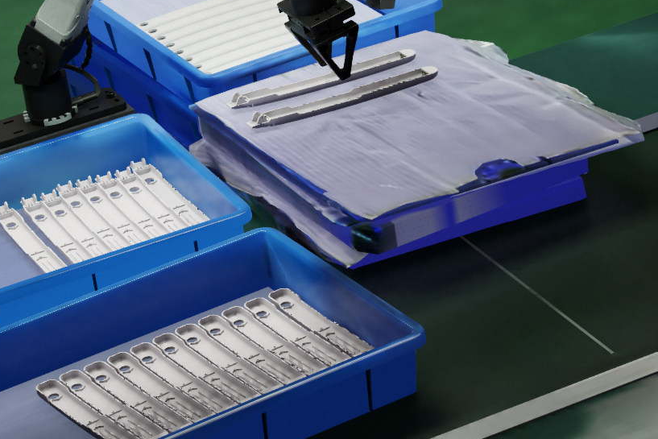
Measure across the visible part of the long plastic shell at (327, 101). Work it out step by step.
True span ≈ 26.4 cm
Edge pixels: (246, 123), (437, 73)
Span in the image = √((437 − 246)² + (123 − 73)²) = 197 px
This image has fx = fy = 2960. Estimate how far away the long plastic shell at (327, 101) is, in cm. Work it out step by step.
Depth = focal length × true span / span in the image = 2960 × 26.4 / 197 = 396.7 cm
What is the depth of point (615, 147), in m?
3.607
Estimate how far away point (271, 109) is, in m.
3.828
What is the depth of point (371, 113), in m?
3.773
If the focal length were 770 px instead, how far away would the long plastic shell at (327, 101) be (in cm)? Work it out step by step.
Depth = focal length × true span / span in the image = 770 × 26.4 / 197 = 103.2 cm
